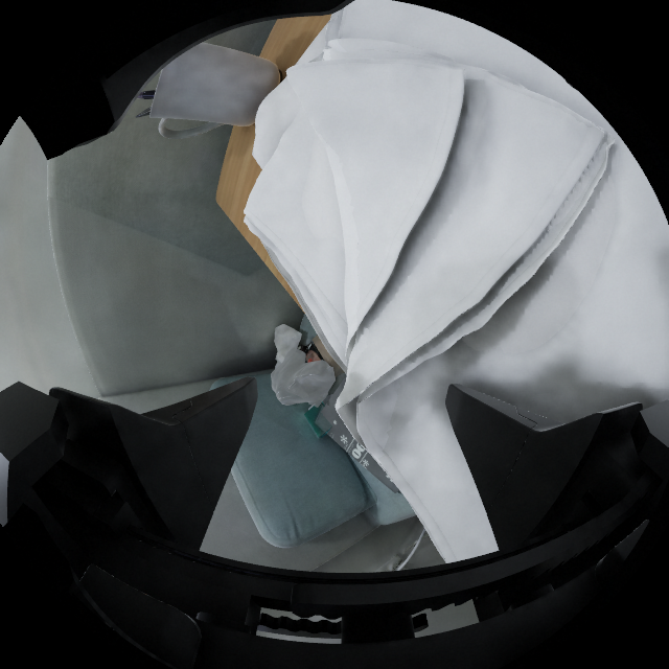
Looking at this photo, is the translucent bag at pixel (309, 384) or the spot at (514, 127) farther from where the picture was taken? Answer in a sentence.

The translucent bag at pixel (309, 384) is the more distant one.

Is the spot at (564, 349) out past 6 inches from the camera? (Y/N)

N

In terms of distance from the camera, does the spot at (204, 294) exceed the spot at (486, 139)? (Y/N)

Y

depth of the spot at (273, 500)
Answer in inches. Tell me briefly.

About 19.5 inches from the camera.

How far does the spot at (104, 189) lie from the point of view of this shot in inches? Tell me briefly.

11.0 inches, roughly.

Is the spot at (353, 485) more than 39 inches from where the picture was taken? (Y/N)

N

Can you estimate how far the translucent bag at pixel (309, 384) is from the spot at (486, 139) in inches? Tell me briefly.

Close to 22.0 inches.

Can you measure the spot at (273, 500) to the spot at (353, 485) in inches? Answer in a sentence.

It's about 8.2 inches.

